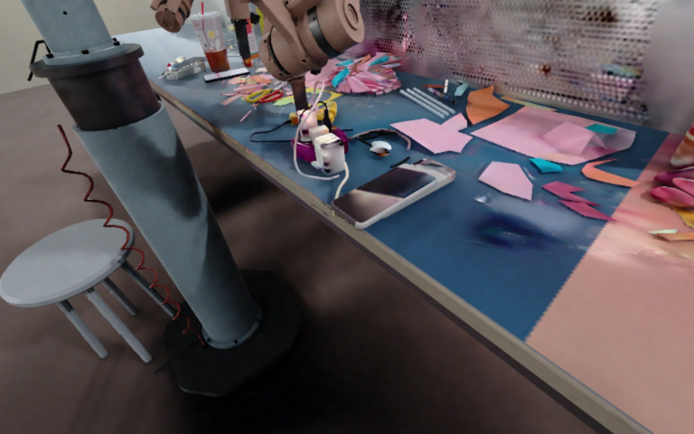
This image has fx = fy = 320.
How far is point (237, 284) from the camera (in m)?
1.013
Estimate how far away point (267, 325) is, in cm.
114.1
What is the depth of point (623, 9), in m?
0.578
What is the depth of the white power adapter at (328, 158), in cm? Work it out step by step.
Actual size ~ 7.2 cm
Edges: (328, 133), (328, 175)
Size in the image = 175 - 133 = 42 px
Depth = focal length * actual size / size in the image = 320 * 7.2 / 42 = 54.9 cm
